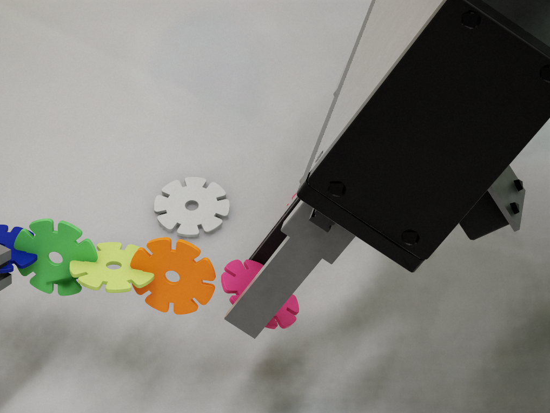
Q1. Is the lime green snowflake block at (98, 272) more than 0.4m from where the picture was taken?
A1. Yes

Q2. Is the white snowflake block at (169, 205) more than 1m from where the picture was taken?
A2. No

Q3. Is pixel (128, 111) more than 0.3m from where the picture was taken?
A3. Yes

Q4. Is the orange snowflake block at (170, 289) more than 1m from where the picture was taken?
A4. No

